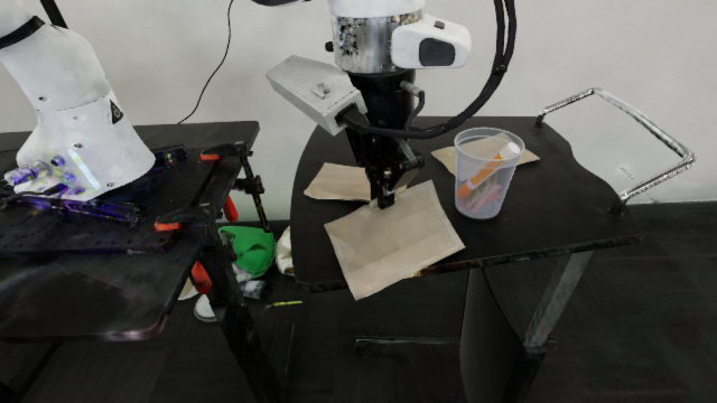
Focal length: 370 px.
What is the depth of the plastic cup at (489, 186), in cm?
54.3
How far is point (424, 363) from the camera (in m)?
1.393
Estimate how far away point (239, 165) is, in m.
0.772
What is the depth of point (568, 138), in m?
1.633
